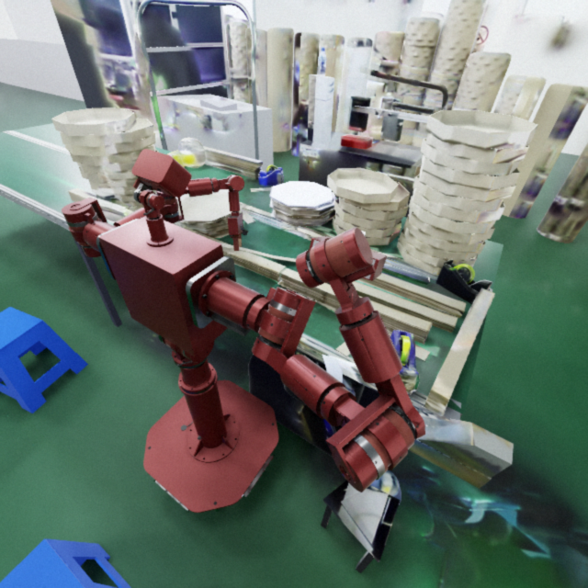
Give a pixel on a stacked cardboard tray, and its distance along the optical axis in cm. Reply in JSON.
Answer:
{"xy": [472, 178], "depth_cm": 116.6}

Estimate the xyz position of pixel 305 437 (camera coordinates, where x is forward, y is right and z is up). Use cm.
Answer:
(168.1, 6.1, -76.0)

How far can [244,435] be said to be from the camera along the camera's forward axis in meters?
1.547

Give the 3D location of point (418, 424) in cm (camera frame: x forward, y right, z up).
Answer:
(48.6, 19.0, -19.9)

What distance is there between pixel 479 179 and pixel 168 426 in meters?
1.727

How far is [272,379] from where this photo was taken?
5.187ft

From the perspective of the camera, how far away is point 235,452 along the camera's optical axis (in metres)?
1.483

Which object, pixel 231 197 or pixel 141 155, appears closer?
pixel 141 155

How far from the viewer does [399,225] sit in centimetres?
166.9

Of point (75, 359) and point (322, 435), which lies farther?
point (75, 359)

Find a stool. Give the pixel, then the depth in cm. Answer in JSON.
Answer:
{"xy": [24, 339], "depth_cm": 172.5}

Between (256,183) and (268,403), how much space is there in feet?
4.891

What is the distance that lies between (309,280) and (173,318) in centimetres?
52.0

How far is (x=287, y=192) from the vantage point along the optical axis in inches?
72.76

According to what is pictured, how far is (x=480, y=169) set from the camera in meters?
1.132

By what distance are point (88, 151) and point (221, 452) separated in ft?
5.249

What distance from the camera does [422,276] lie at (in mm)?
1450

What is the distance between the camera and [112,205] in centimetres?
177.6

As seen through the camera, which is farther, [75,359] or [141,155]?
[75,359]
